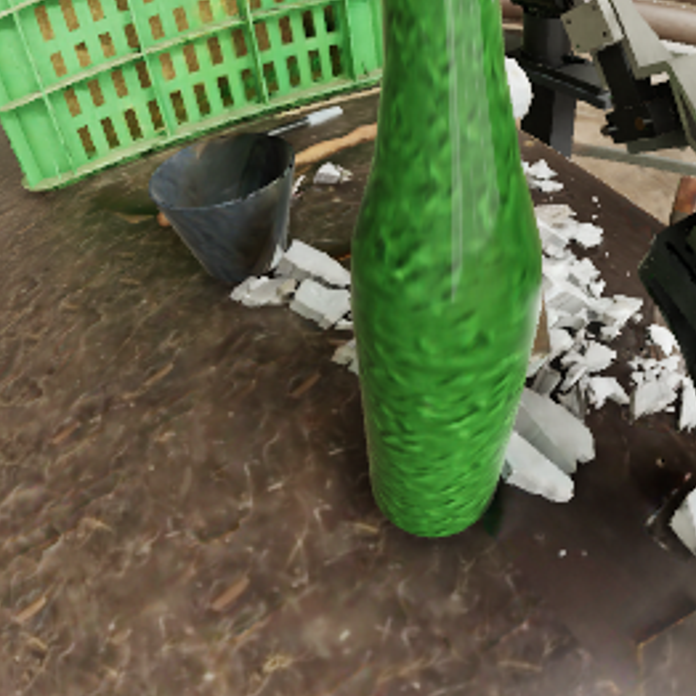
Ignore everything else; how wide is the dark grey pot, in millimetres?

79

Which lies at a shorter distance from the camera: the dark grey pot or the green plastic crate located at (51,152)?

dark grey pot

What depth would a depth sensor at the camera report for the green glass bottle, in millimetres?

168

